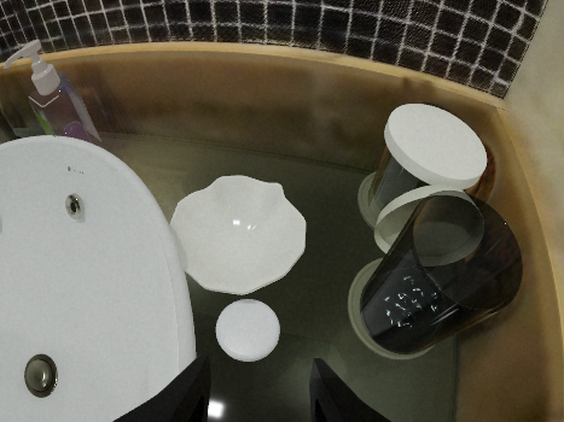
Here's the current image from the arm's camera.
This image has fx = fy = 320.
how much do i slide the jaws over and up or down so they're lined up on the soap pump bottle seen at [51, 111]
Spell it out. left by two hundred three millimetres; up by one hundred five millimetres
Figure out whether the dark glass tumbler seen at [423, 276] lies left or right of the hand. right
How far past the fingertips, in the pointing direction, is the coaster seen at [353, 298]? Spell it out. one hundred thirteen millimetres
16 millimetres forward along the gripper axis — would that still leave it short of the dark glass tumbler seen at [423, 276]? yes
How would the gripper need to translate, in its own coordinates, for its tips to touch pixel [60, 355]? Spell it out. left by two hundred twenty-eight millimetres; down by one hundred forty-seven millimetres; forward by one hundred thirty-four millimetres
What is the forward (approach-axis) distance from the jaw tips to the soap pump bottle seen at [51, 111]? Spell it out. one hundred seventy-nine millimetres
